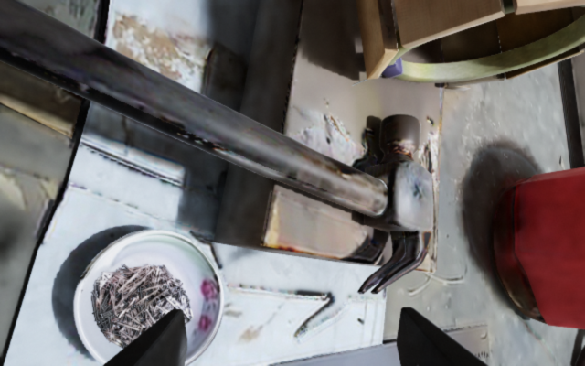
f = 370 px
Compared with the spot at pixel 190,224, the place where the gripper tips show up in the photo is lower.
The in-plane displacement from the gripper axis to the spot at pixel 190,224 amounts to 0.085 m to the left and 0.081 m down.
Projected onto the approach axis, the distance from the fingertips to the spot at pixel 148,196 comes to 0.193 m.
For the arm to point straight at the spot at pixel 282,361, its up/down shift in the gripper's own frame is 0.215 m down.
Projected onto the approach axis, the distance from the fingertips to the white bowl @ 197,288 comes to 0.166 m.
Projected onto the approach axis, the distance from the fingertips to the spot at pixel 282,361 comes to 0.171 m.
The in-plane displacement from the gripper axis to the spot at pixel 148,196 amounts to 0.114 m to the left and 0.052 m down.
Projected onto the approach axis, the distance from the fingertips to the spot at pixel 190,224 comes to 0.196 m.
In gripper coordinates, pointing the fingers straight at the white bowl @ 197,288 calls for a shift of 0.076 m to the left and 0.124 m down.
